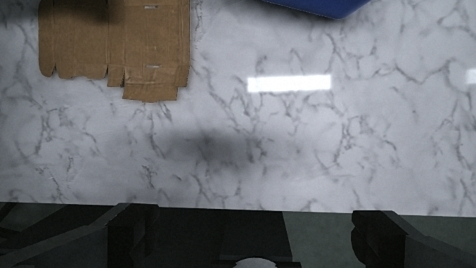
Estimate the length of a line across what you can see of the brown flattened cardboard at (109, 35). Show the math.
Physical size ≈ 28.2 cm
Edge pixels: (37, 35), (189, 35)
Size in pixels = 189 − 37 = 152 px
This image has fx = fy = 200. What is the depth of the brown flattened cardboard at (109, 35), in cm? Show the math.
Distance from the camera = focal length × physical size ÷ size in pixels = 200 × 28.2 ÷ 152 = 37.1 cm
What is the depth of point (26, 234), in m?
0.431
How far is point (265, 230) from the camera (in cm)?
46.0
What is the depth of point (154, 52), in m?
0.367
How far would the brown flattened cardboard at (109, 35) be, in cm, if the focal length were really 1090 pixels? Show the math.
Distance from the camera = focal length × physical size ÷ size in pixels = 1090 × 28.2 ÷ 152 = 202.2 cm
